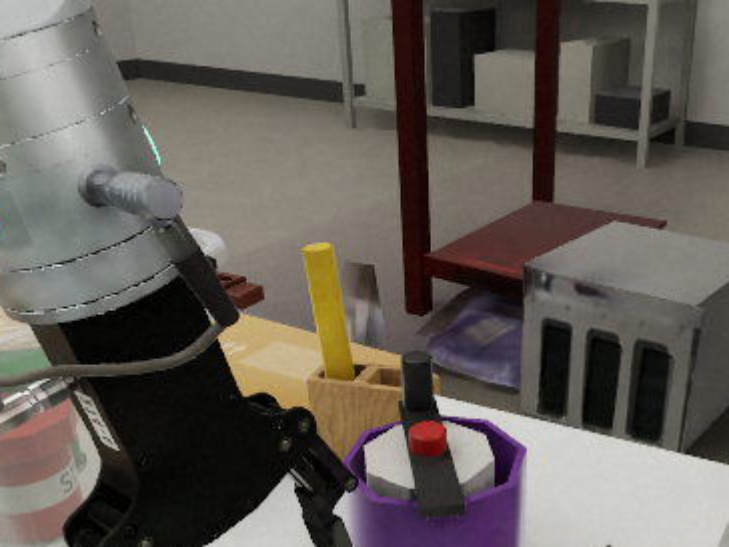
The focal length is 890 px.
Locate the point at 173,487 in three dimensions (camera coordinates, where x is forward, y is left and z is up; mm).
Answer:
(314, 62, -74)

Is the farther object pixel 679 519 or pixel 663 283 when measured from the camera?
pixel 663 283

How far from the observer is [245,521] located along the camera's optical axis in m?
0.526

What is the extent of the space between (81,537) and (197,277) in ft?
0.382

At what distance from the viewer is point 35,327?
0.301m

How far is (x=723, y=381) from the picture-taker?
130.9 cm

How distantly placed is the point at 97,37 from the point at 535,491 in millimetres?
367

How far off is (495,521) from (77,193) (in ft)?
0.776

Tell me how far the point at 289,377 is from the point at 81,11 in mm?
544

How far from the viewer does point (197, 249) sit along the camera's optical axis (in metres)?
0.258

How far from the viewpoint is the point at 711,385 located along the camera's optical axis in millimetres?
1267

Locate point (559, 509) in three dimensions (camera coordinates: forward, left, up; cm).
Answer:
(50.8, -11.6, -14.1)

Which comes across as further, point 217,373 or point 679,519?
point 679,519

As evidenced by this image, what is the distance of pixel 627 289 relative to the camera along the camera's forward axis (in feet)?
3.947

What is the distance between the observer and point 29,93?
255 mm

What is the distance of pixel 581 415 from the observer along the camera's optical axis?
131.2cm

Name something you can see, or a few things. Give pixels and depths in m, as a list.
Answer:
- grey slotted box (655, 403): 1.229 m
- octagonal crank lid (439, 483): 0.399 m
